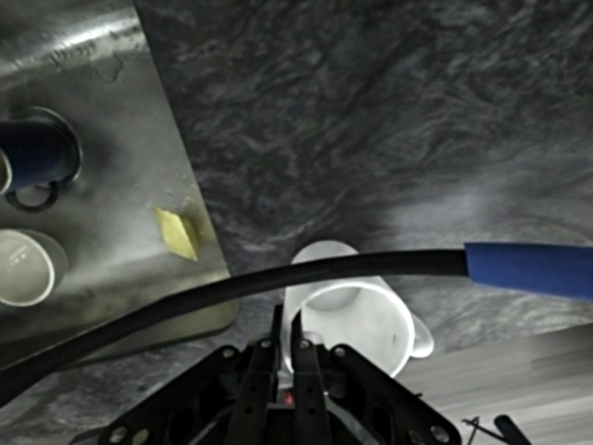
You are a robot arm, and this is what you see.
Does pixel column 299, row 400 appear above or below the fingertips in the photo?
below
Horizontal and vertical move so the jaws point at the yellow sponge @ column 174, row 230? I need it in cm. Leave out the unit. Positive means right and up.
[-16.3, +1.2]
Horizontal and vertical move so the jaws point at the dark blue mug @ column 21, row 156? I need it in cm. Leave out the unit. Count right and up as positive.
[-32.4, +11.1]
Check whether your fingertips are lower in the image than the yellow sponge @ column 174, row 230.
yes
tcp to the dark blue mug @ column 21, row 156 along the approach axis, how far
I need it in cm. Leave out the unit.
15.7
